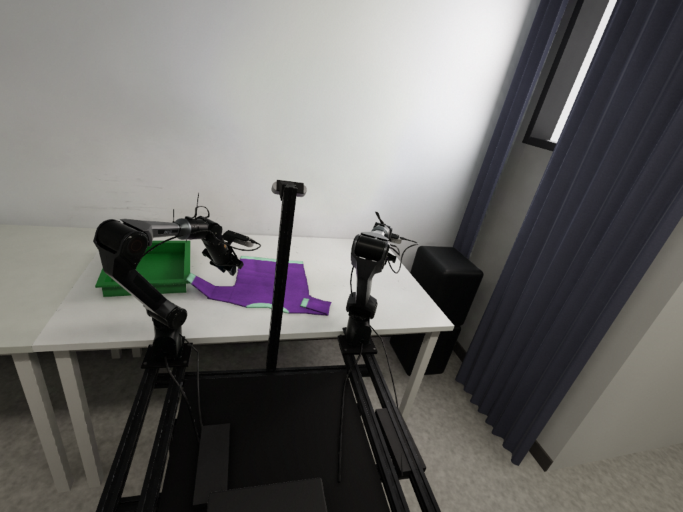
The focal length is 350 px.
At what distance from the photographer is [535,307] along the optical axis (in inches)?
63.38

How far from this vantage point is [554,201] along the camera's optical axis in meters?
1.54

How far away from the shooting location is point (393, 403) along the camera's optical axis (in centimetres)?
101.8

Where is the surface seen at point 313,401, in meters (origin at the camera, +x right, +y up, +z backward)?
(-0.081, -0.423, -1.007)

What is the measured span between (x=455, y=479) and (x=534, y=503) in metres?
0.36

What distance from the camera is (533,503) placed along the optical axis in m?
1.58

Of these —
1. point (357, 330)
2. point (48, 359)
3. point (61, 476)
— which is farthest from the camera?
point (48, 359)

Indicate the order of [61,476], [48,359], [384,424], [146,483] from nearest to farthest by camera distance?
[146,483] → [384,424] → [61,476] → [48,359]

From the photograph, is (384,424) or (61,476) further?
(61,476)

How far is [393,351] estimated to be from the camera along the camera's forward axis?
234.3 centimetres

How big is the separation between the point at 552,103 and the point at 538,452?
71.48 inches

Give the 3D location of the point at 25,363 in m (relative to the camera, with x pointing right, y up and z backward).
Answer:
(-0.932, -0.315, -1.016)

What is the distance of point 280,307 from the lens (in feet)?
3.22

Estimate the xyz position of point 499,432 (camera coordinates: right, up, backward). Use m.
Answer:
(0.827, -0.925, -1.810)

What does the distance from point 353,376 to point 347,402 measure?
86mm

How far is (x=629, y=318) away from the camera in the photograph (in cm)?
139.5

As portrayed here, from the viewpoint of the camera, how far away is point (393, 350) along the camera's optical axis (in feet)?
7.60

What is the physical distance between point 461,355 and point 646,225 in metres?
1.43

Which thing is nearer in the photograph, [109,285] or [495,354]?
[109,285]

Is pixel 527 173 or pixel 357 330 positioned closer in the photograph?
pixel 357 330

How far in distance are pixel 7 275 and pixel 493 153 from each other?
7.323 ft

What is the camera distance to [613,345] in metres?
1.45

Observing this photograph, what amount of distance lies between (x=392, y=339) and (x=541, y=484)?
1059 millimetres
